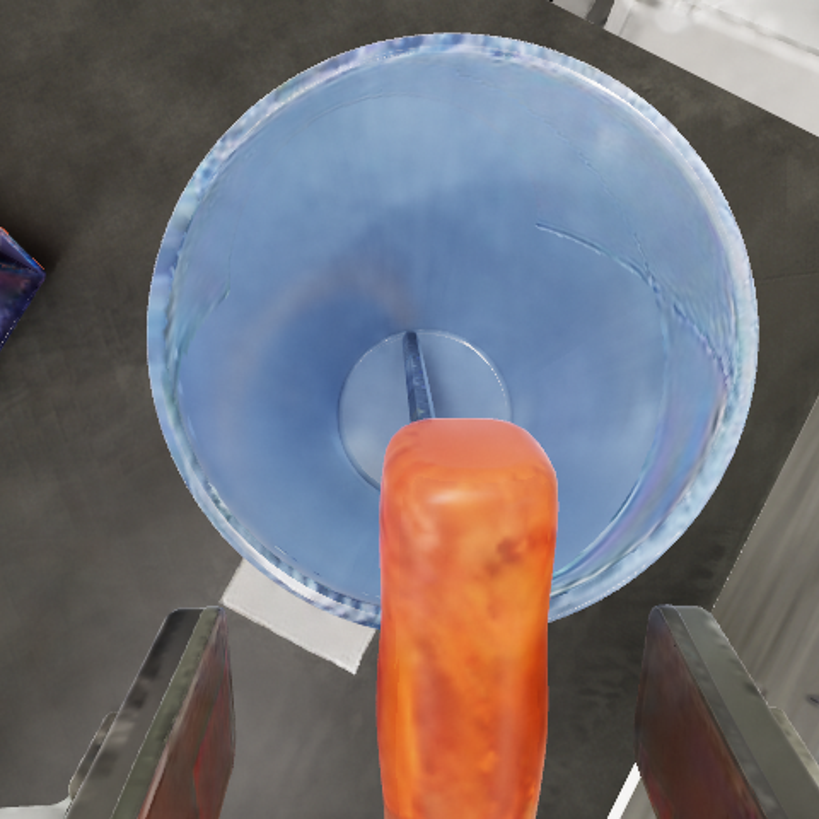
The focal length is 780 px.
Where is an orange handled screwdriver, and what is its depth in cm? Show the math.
Position in the image: (473, 714)
Edge pixels: (380, 574), (552, 577)
Size in pixels = √((552 - 380)² + (577 - 574)²) = 172 px
True size ≈ 1.7 cm
Distance = focal length × true size / size in pixels = 780 × 1.7 / 172 = 7.7 cm
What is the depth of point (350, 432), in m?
0.243
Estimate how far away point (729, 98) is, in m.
0.259
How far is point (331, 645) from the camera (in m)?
0.241
